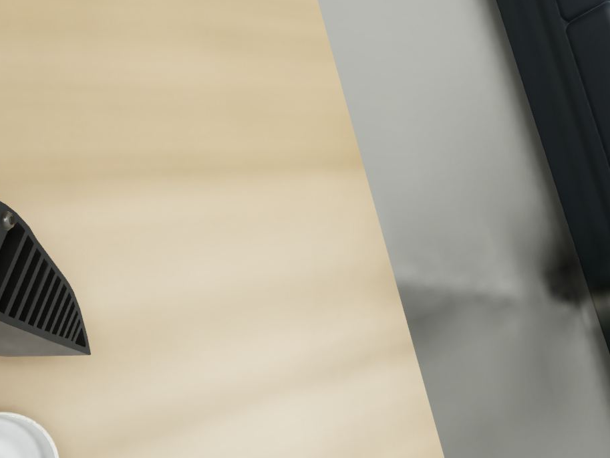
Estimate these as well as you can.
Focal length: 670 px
[INFO] estimated depth of the point at <31, 269>: 15.1cm
[INFO] sensor-to-point at <53, 291> distance: 15.9cm
[INFO] camera range to the point at <0, 230>: 13.9cm
